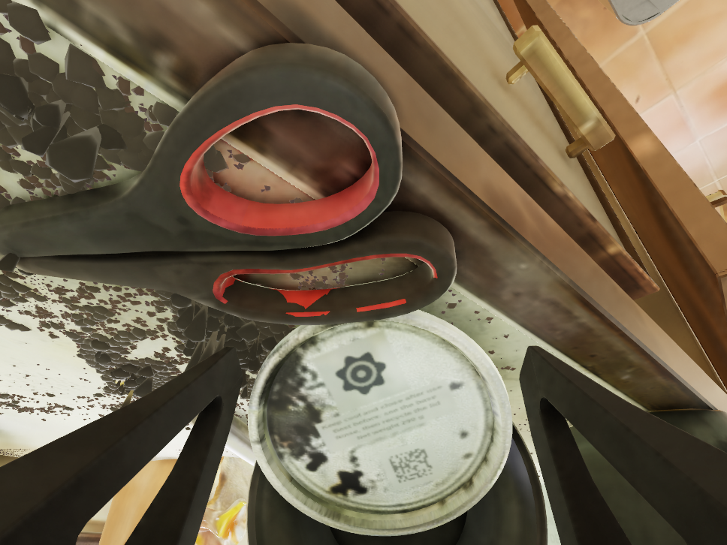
measured depth of the white round lid at [408, 410] (cm): 12.9
measured depth of the spot at [601, 328] (cm): 12.9
measured depth of the spot at [301, 396] (cm): 13.0
measured depth of the spot at [52, 429] (cm): 27.9
measured depth of the spot at [318, 506] (cm): 13.8
measured depth of the spot at [568, 298] (cm): 11.6
